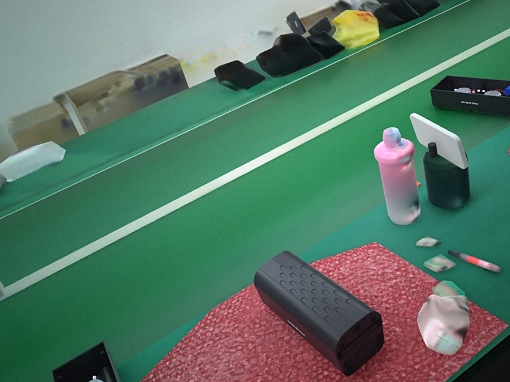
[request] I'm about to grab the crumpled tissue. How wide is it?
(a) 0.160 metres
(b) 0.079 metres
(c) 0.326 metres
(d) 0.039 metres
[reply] b
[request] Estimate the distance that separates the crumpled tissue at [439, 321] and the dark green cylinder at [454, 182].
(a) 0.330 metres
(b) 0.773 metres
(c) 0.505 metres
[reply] a
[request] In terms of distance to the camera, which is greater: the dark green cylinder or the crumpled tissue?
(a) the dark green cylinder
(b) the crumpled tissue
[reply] a
